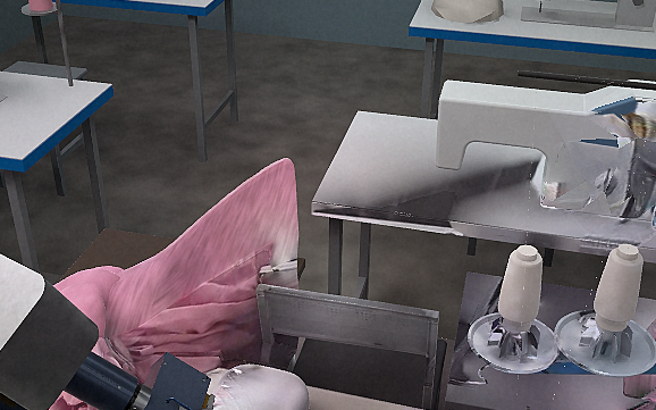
the depth at the thread stand trays located at x=498, y=342 (meters)? Format: JSON
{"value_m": 1.20}
Compare the depth of the surface at x=279, y=274 and the thread cone located at x=616, y=270. Which is farther? Format: JSON
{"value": "surface at x=279, y=274"}
Tell me the distance from the camera to the surface at x=237, y=362. Measure in meters. Format: JSON
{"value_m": 1.63}
Check the photo: how much farther is the surface at x=380, y=367 than the surface at x=289, y=212 (meters)? Format: JSON
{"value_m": 0.26}
Can you estimate how far the surface at x=440, y=352 is from the thread stand trays located at x=498, y=342 (meters)? Format: JSON
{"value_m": 0.88}
Distance from camera to the surface at x=108, y=268: does it exceed 0.8 m? Format: JSON
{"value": true}
